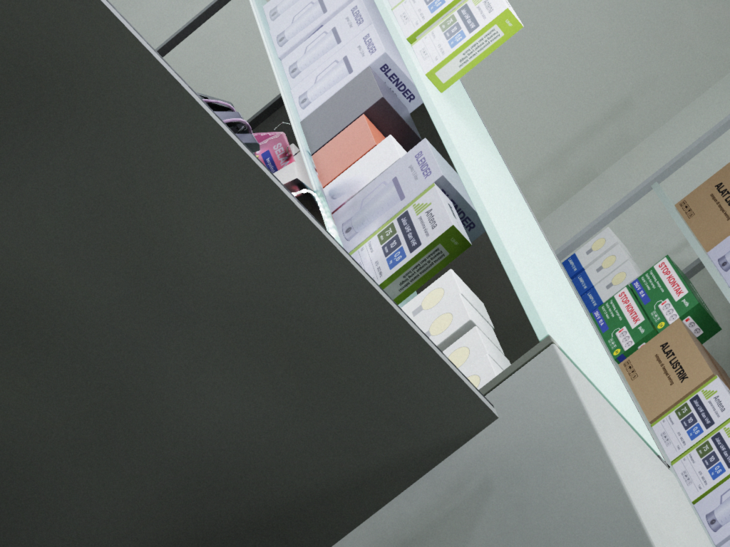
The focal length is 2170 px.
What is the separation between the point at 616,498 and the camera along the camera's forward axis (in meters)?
3.37

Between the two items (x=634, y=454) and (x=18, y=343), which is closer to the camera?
(x=18, y=343)

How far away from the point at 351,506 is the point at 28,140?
0.86 m

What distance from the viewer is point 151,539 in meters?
3.64

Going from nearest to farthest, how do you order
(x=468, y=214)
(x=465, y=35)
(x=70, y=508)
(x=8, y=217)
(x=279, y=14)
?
(x=8, y=217)
(x=70, y=508)
(x=468, y=214)
(x=465, y=35)
(x=279, y=14)

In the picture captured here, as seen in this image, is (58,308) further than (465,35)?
No

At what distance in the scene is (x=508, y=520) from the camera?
3520 mm

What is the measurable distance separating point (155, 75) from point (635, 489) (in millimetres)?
1002

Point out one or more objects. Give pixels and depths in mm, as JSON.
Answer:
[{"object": "slim antenna carton", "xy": [438, 233], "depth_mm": 4388}]

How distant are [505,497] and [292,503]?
36.5 cm

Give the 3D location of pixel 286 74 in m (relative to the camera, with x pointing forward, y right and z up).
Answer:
(5.551, -0.202, 0.510)

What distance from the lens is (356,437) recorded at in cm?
361.8

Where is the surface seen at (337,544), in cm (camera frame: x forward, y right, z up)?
(380.2, -4.8, -47.6)

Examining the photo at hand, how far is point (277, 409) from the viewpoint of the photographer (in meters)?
3.57

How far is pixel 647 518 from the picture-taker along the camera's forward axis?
3357mm

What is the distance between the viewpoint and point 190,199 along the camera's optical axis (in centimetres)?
337.3

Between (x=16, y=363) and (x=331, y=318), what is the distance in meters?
0.51

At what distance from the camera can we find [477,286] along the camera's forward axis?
4.87 m
